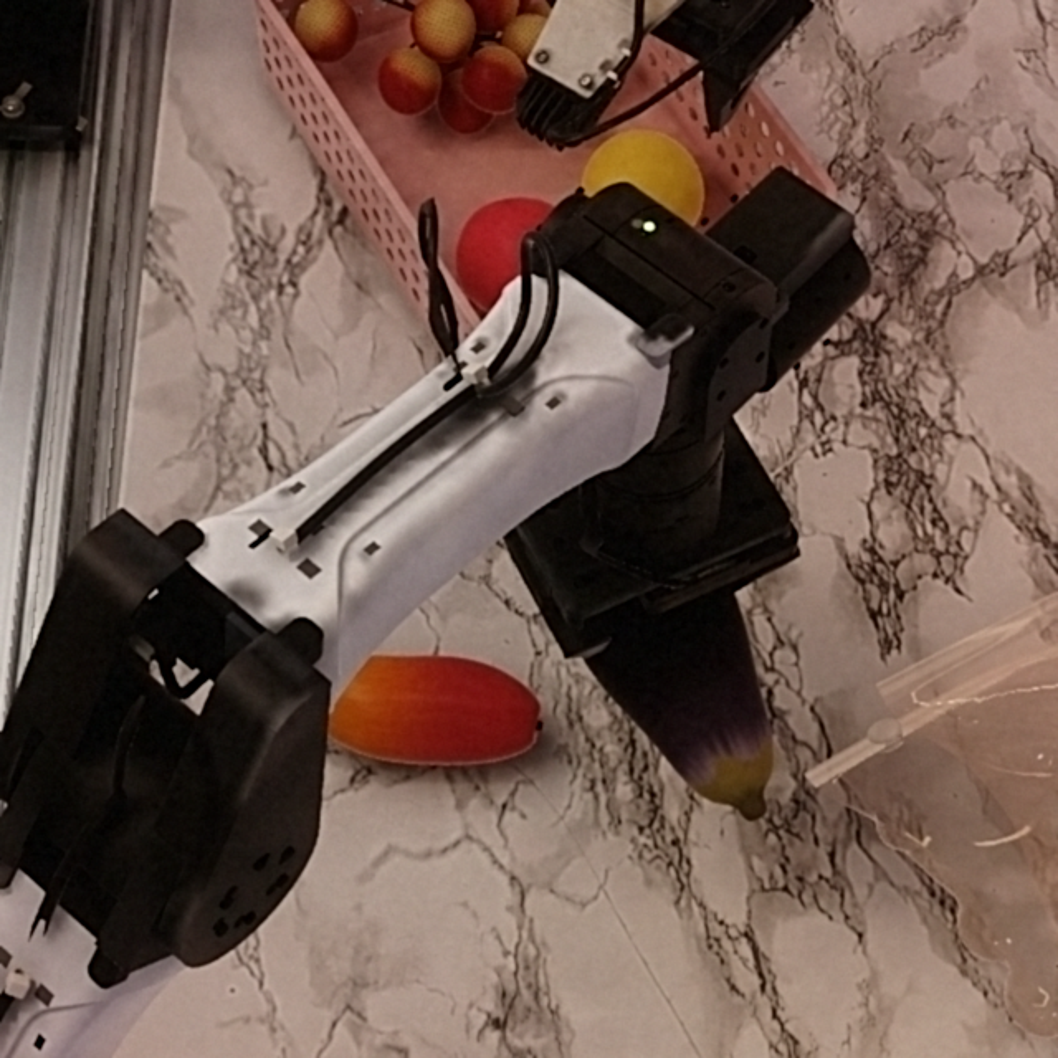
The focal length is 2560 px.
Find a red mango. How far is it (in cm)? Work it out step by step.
Pixel: (485, 729)
Endpoints: (433, 763), (438, 654)
Size in pixels = √((438 − 433)² + (763 − 654)²) = 109 px
Physical size ≈ 5.1 cm
Depth = focal length × physical size ÷ size in pixels = 2560 × 5.1 ÷ 109 = 119.8 cm
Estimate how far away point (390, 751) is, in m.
1.186
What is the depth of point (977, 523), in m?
1.302
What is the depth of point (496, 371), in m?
0.842
